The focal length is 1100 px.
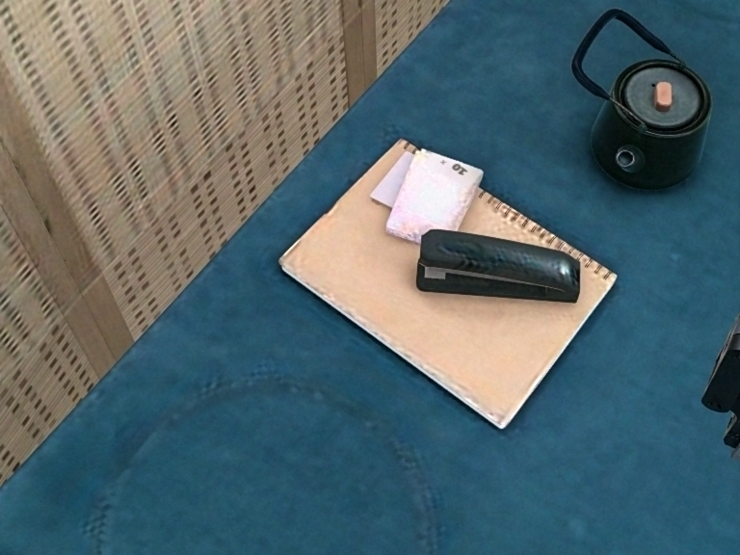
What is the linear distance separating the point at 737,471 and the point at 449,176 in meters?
0.307

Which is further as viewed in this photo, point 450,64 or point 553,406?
point 450,64

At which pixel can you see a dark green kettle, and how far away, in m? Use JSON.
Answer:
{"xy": [638, 156], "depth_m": 0.832}

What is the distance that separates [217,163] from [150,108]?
0.180 meters

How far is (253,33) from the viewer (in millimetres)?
1162

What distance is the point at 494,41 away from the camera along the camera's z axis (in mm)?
958

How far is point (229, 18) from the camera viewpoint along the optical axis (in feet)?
3.636

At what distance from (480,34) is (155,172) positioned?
1.273 feet

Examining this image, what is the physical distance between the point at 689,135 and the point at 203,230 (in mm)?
659

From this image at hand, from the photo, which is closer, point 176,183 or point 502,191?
point 502,191

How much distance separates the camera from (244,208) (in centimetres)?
137.4

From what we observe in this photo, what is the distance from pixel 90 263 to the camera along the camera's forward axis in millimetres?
1142

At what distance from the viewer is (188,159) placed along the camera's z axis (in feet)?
3.918

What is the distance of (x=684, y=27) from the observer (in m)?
0.961

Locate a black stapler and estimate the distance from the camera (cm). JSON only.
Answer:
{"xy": [488, 266], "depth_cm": 79.4}

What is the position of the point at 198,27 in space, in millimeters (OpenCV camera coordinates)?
(-167, -243, 1072)

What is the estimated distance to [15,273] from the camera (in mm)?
1035

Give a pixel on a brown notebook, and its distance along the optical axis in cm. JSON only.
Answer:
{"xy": [468, 336], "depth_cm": 81.6}

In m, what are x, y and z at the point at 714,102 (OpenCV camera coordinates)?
(0.289, -0.147, 0.923)
